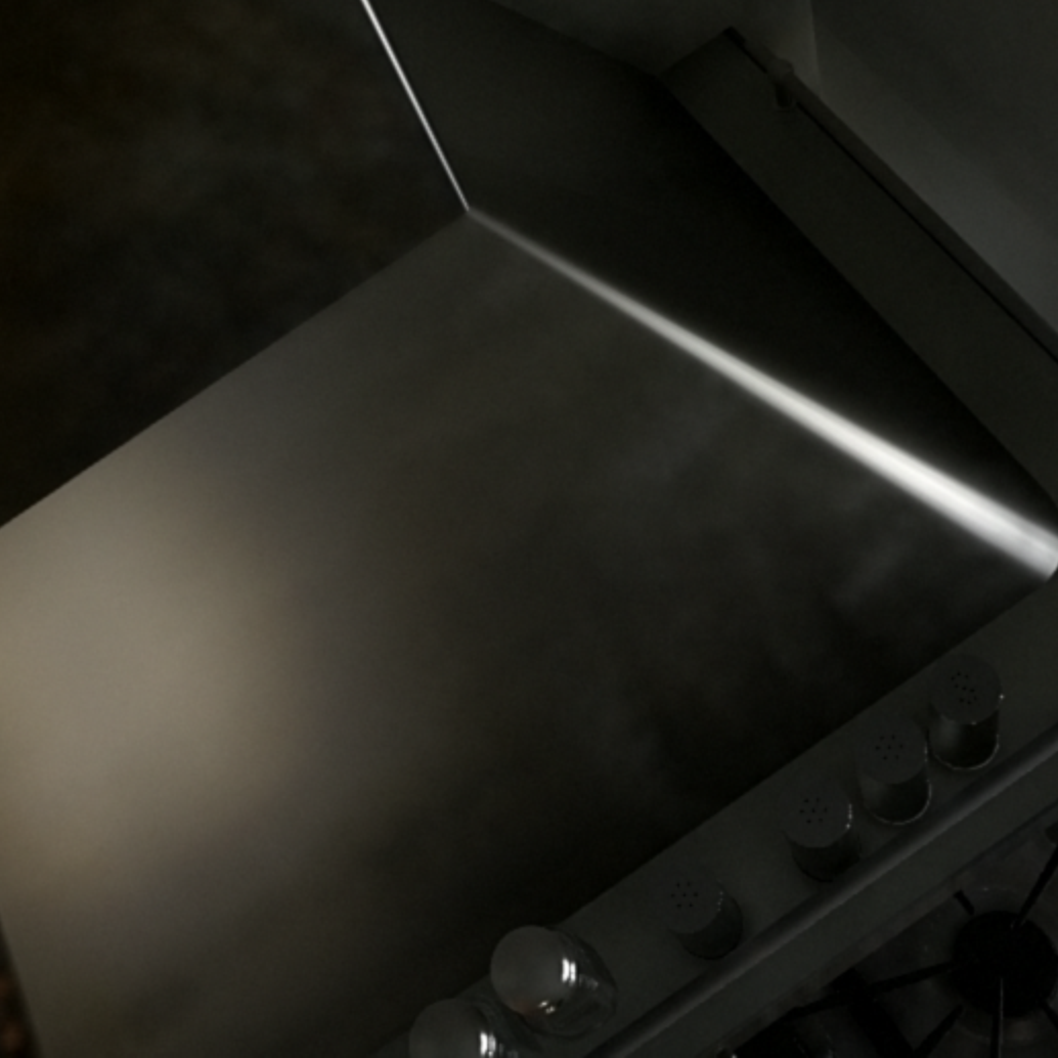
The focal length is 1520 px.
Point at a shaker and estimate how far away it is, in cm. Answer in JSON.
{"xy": [905, 776], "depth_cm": 66.0}
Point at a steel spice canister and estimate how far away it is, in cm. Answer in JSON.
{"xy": [952, 737], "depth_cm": 68.8}
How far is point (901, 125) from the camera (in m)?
0.979
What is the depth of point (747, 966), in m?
0.688
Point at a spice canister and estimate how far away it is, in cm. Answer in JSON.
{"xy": [700, 909], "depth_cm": 65.8}
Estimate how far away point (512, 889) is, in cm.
72.9
